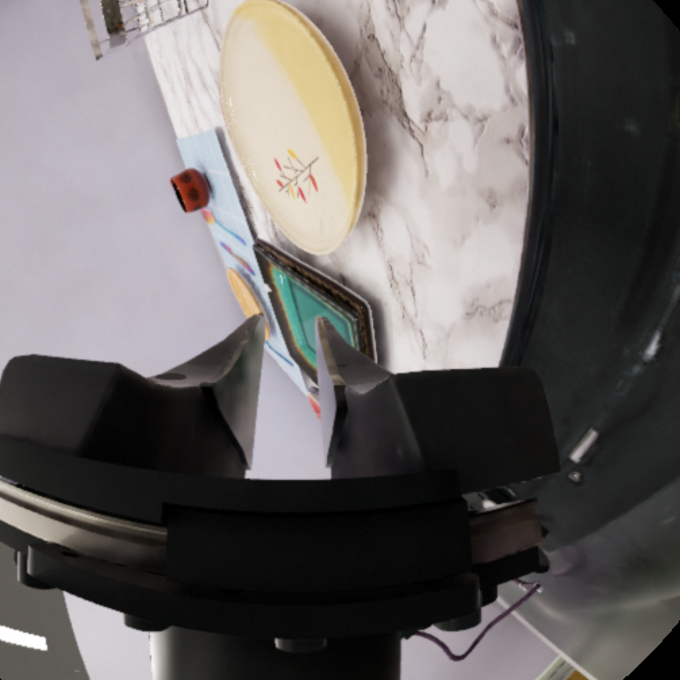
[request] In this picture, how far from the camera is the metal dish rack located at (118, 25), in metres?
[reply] 0.110 m
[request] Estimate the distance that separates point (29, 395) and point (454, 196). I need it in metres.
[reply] 0.181 m
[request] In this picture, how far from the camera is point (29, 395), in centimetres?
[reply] 2.7 cm
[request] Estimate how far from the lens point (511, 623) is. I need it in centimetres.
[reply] 37.8 cm
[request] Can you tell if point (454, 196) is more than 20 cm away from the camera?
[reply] No
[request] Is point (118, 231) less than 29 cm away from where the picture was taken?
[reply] No
